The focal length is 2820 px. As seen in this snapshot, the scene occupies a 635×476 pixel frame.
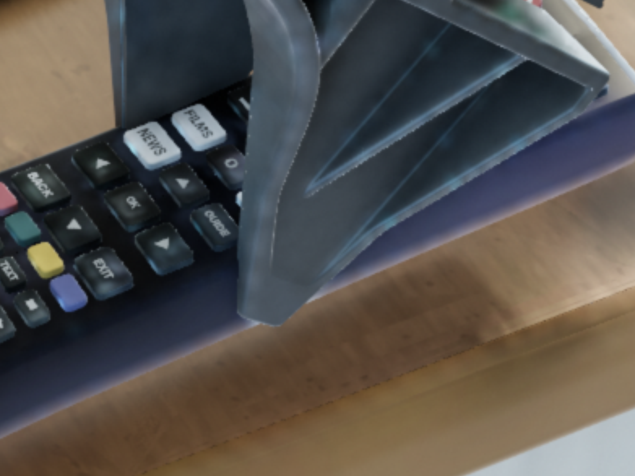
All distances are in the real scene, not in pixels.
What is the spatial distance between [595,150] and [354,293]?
0.06m

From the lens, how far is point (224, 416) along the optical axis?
54.7 centimetres

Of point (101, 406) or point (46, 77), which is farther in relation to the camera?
point (46, 77)

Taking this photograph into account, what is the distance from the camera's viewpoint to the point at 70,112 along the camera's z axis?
609 mm

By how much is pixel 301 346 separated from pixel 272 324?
38mm

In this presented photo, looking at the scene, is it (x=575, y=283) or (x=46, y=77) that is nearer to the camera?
(x=575, y=283)

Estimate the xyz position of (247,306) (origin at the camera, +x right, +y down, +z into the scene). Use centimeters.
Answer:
(-1.3, 1.2, 51.4)

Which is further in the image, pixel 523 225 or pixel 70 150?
pixel 523 225

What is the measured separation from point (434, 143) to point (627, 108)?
0.05 metres

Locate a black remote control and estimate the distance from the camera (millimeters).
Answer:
(120, 285), 501 millimeters

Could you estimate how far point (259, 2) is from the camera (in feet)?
1.47

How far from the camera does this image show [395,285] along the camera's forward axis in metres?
0.57

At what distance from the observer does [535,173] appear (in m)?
0.54

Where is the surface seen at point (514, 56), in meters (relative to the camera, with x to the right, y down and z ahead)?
(0.033, -0.031, 0.476)

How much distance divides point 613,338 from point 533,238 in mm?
28

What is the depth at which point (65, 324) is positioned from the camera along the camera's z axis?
496 mm

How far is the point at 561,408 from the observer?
57.7 centimetres

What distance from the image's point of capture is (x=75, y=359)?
50.1 centimetres
